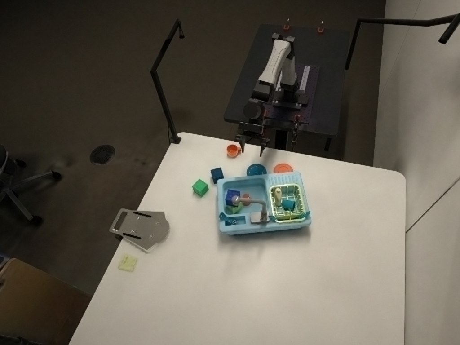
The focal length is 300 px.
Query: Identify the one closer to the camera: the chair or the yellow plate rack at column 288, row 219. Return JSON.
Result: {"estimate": "yellow plate rack"}
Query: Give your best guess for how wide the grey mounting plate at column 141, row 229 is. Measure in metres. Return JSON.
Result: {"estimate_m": 0.17}
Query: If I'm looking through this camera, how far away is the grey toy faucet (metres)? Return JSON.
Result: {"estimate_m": 1.27}
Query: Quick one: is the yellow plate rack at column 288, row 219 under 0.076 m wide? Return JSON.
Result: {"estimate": false}
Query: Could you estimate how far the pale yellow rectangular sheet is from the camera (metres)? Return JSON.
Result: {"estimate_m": 1.34}
